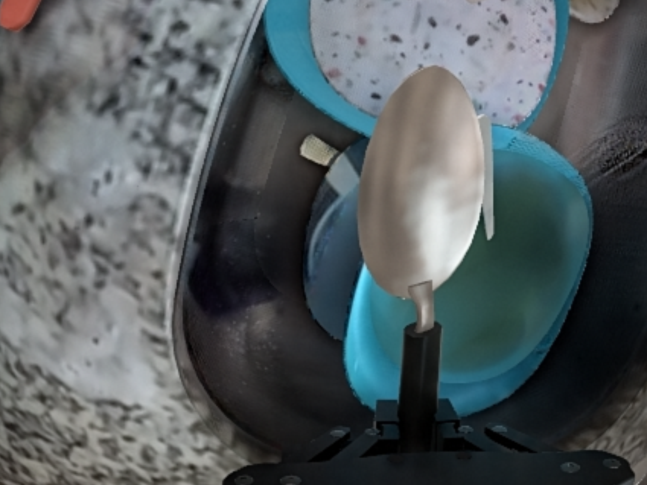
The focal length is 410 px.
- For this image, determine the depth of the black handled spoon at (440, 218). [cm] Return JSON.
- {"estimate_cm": 10.5}
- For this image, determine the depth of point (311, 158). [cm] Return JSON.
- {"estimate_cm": 28.0}
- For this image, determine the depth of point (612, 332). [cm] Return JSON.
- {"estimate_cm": 26.5}
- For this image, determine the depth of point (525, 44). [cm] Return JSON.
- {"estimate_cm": 25.0}
